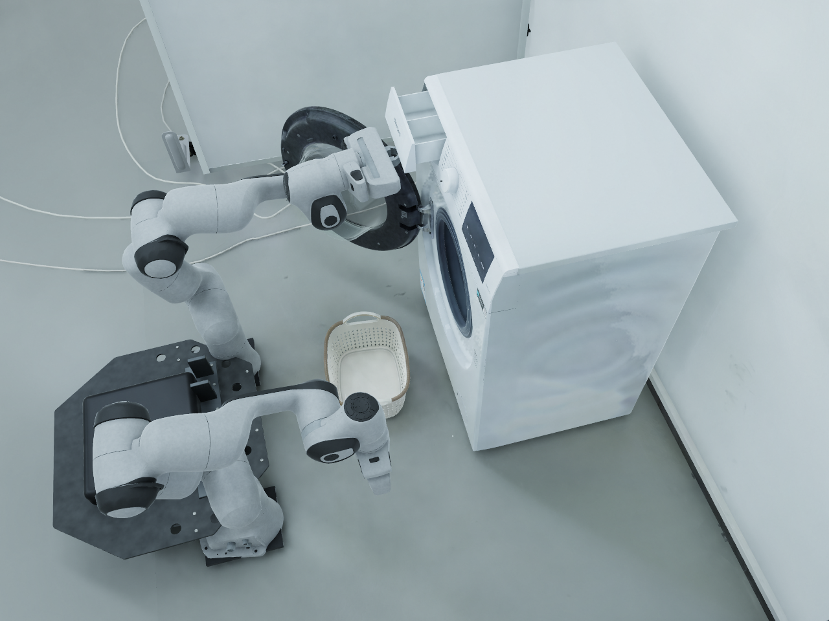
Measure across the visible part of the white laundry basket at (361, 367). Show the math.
Physical span ~ 24.4 cm
Opposite edges: (323, 365), (409, 365)
Span in the image = 409 - 323 = 86 px
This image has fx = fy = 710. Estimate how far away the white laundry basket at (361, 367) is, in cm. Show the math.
Distance from the camera = focal length * physical span / span in the image = 710 * 24.4 / 86 = 201.4 cm
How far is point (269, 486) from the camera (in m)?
2.007
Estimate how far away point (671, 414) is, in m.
2.020
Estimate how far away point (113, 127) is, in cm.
289.4
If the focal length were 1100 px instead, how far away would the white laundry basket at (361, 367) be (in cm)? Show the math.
Distance from the camera = focal length * physical span / span in the image = 1100 * 24.4 / 86 = 312.1 cm
